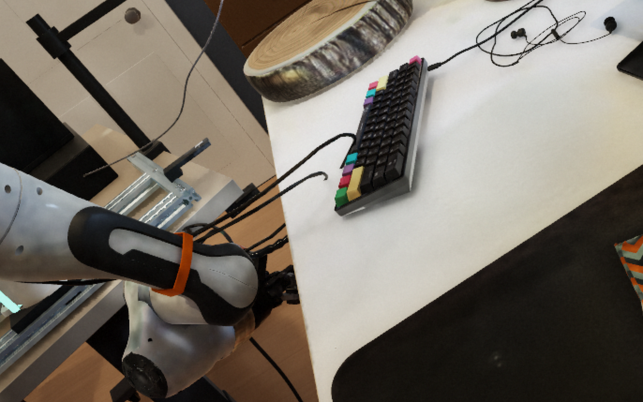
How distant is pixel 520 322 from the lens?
47.4 centimetres

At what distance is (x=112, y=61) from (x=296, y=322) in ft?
4.47

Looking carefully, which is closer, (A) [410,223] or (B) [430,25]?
(A) [410,223]

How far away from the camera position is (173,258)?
0.69m

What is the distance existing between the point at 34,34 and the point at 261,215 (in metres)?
1.15

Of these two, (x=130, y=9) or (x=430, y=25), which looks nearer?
(x=430, y=25)

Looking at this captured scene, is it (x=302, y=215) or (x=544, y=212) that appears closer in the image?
(x=544, y=212)

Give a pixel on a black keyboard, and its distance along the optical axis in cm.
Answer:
(373,157), 74.9 cm

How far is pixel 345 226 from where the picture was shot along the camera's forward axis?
28.81 inches

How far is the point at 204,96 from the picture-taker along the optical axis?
2657mm

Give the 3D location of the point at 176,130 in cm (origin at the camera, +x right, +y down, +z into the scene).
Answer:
(-62.9, -30.9, 270.3)

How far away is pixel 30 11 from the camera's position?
2406mm

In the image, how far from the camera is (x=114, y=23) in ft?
8.09

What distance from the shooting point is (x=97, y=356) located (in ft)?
8.36

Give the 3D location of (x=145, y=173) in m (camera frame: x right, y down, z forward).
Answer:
(-0.335, -0.053, 1.196)

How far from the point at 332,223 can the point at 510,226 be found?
0.817 ft

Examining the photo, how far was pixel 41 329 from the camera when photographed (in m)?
0.96

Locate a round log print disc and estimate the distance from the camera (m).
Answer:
[291, 49], 1.138 m

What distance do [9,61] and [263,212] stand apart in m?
1.17
